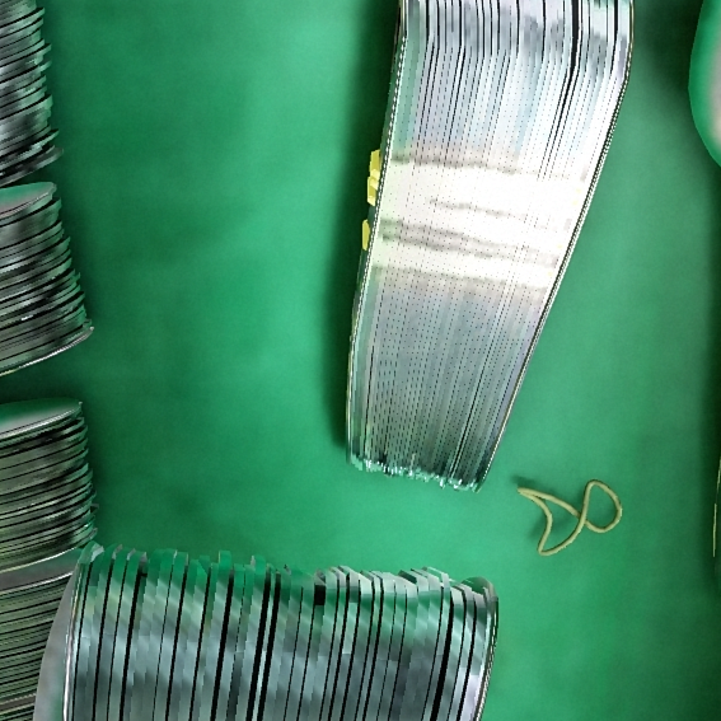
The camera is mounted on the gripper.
Relative to the camera, the twisted rubber band at 528,494 sits at a depth of thirty-two centimetres.
Relative to the camera, pixel 246,336 sits at a depth of thirty-one centimetres.
Relative to the camera, pixel 256,235 sits at a depth of twenty-nine centimetres.
Relative to the camera, pixel 143,563 sits at a depth of eighteen centimetres.
